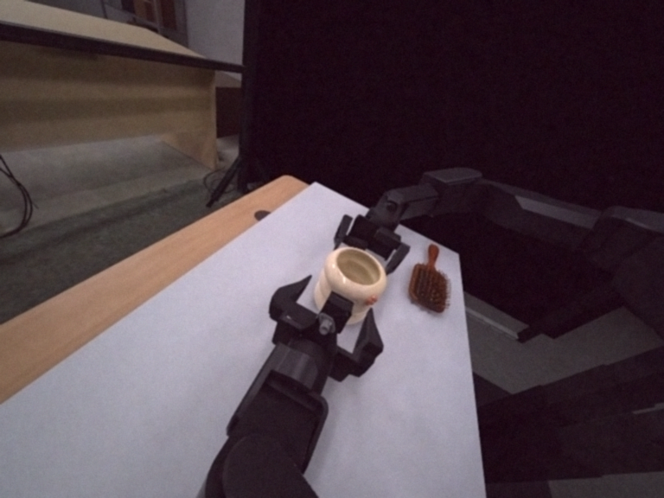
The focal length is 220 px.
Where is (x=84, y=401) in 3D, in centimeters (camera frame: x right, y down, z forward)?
(-25.0, 15.4, 22.7)

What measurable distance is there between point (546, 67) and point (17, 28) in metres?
1.812

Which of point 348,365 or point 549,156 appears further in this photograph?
point 549,156

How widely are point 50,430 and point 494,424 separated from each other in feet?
2.959

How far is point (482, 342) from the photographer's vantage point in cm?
143.0

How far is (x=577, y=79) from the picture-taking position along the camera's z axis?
1.004 meters

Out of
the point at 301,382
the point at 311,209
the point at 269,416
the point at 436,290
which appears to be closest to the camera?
the point at 269,416

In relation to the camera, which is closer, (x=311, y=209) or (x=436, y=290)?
(x=436, y=290)

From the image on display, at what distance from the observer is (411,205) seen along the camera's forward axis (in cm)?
55.3

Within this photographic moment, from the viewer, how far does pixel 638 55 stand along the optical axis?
89.8 centimetres

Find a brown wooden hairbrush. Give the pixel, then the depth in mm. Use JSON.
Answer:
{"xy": [432, 291], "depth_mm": 465}

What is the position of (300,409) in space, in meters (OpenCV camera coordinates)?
(-0.029, 0.147, 0.206)

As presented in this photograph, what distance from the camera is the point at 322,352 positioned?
24.3 cm

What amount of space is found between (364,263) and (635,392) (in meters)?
0.583

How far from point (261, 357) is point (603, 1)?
66.58 inches

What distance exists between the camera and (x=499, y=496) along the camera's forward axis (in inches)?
26.18

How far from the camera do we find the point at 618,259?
1.440 feet

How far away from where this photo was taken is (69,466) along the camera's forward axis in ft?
0.644
